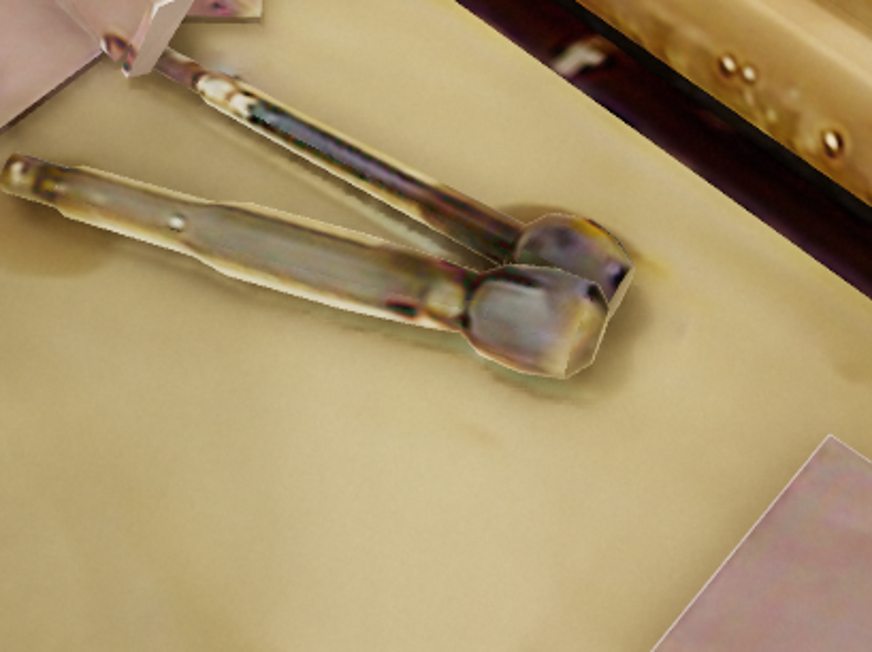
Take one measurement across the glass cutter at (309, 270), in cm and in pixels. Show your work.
Real size: about 13.6 cm
Endpoints: (70, 218), (603, 334)
Size in pixels = sqrt((603 - 70)^2 + (334 - 218)^2) = 545 px
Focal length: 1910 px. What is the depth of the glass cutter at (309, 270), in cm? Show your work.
Depth = focal length * real size / size in pixels = 1910 * 13.6 / 545 = 47.7 cm
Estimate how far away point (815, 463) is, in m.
0.436
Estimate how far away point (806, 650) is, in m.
0.408
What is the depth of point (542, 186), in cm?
50.1
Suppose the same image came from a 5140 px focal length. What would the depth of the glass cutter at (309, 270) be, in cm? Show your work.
Depth = focal length * real size / size in pixels = 5140 * 13.6 / 545 = 128.3 cm
